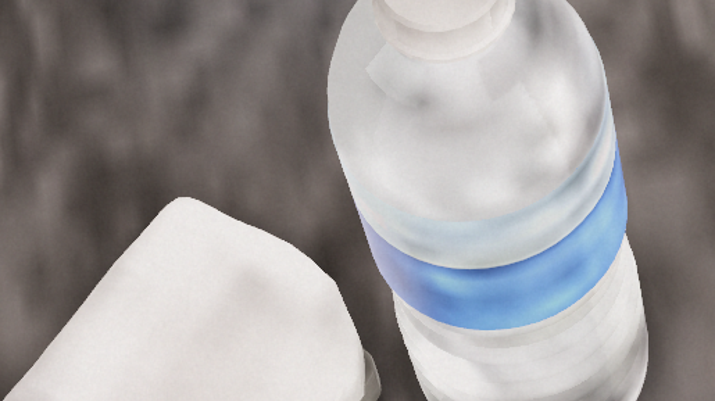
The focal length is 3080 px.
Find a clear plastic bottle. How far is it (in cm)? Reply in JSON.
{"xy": [501, 211], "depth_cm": 68.3}
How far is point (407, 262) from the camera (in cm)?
71.7
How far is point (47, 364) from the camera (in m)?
0.813
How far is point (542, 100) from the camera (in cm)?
66.9
